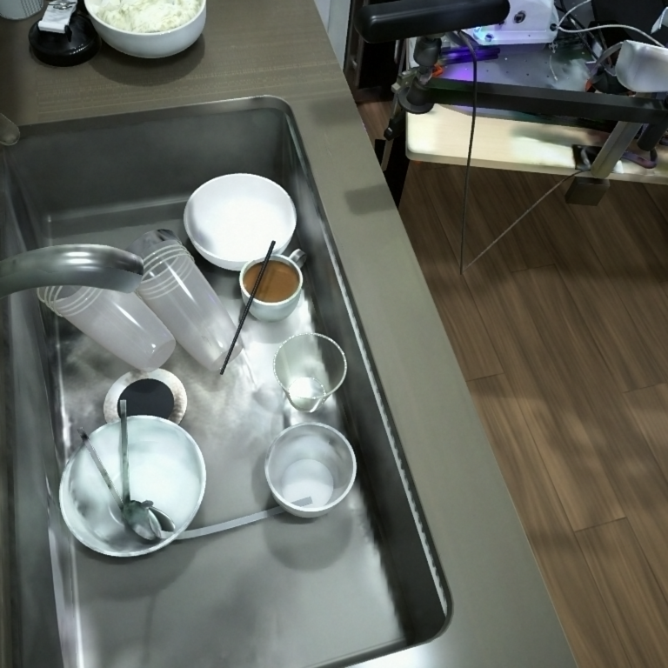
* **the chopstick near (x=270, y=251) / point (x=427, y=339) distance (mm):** 298
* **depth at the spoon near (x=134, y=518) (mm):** 751
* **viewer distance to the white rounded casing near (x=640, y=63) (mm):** 831
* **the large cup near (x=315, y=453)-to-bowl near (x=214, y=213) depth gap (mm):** 172
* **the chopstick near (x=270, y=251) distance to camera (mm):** 904
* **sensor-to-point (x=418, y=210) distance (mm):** 2029
